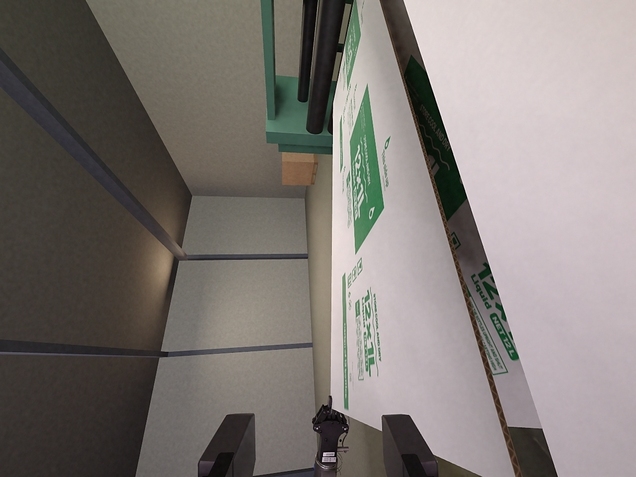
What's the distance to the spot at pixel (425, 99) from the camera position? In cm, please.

50.3 centimetres

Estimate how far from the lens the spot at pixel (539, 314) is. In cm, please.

11.1 centimetres

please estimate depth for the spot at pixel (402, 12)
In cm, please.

59.8 centimetres

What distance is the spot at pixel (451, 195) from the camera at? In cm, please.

42.7 centimetres

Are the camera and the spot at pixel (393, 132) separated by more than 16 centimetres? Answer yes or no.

yes

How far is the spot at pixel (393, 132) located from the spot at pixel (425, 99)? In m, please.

0.198 metres

